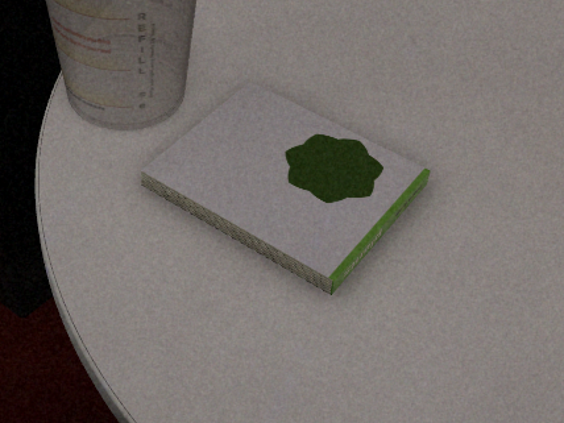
| the small book at <295, 183> z-depth | 48.2 centimetres |
| pixel <88, 413> z-depth | 122.6 centimetres |
| estimated depth of pixel <413, 32> | 60.3 centimetres |
| pixel <552, 338> range from camera | 44.0 centimetres |
| dist pixel <538, 128> to the small book at <295, 183> | 16.0 centimetres |
| pixel <92, 377> to pixel <88, 413> straight line | 85.3 centimetres |
| deeper object, pixel <92, 377> vs pixel <538, 128> | Pixel <538, 128> |
